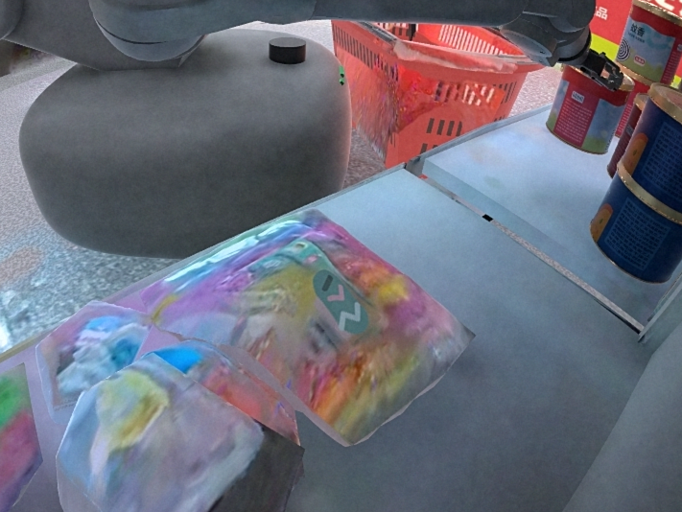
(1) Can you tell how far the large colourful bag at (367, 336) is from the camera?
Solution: Approx. 13.5 inches.
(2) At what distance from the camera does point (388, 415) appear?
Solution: Approx. 11.9 inches.
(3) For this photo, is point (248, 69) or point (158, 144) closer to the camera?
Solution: Point (158, 144).
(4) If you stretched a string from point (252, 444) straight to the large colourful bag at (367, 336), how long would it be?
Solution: Approx. 5.1 inches.
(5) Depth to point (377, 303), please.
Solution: Approx. 14.5 inches.
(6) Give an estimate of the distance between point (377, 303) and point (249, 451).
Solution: Approx. 6.6 inches.
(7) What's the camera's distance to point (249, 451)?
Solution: Approx. 9.6 inches.
